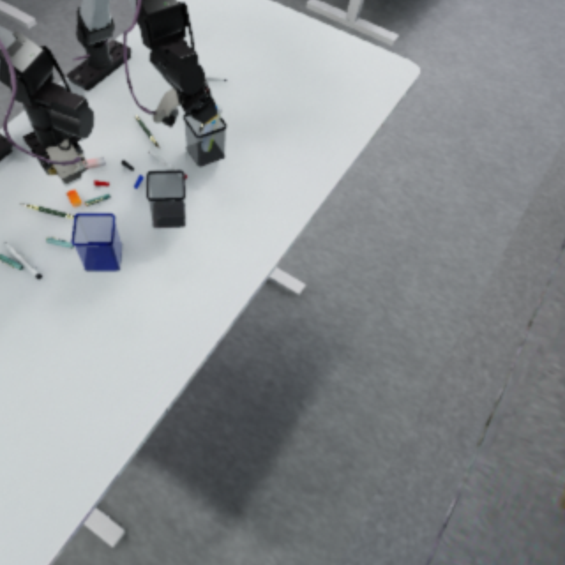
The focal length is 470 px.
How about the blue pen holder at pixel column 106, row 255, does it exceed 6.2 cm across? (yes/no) Yes
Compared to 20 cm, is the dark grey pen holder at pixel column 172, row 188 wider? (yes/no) No
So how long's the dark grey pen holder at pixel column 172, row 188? Physically, the dark grey pen holder at pixel column 172, row 188 is about 12.5 cm in length.
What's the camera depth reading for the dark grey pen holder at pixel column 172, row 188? The dark grey pen holder at pixel column 172, row 188 appears at a camera distance of 110.4 cm.
